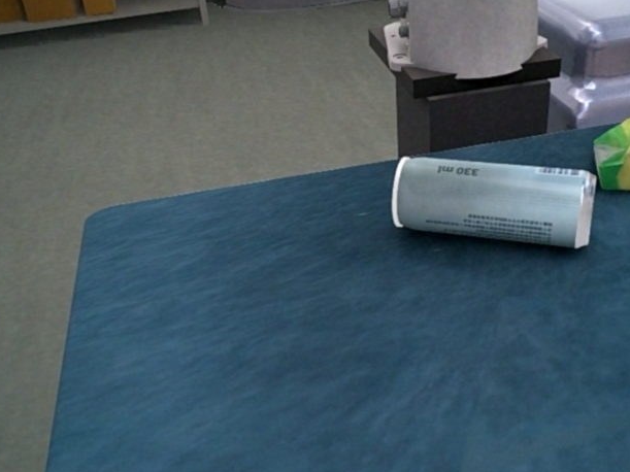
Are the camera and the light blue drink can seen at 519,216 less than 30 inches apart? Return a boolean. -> True
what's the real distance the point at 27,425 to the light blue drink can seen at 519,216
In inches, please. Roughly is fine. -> About 50 inches apart.
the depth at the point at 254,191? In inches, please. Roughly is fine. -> I'd estimate 26 inches.
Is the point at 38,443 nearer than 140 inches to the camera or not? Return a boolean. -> True
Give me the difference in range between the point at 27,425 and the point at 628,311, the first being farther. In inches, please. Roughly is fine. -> Roughly 40 inches farther from the camera.
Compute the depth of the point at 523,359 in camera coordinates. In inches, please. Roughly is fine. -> I'd say 17 inches.
